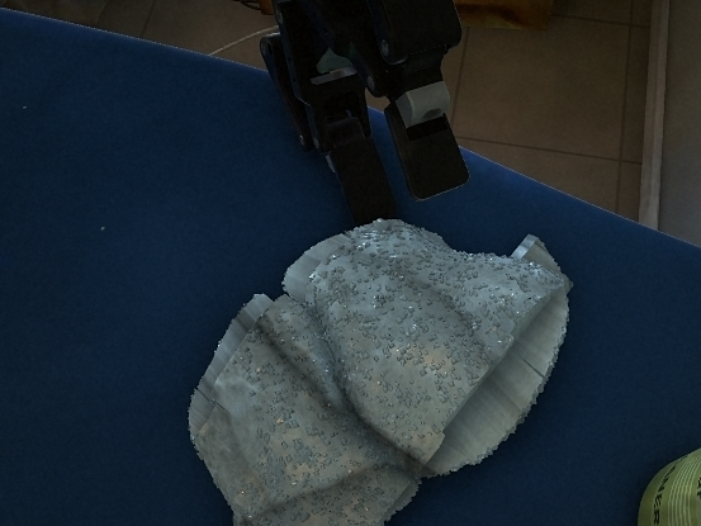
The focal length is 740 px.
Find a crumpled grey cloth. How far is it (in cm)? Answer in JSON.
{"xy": [413, 368], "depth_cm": 26.9}
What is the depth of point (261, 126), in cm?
37.8
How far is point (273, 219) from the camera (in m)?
0.359
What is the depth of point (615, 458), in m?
0.317
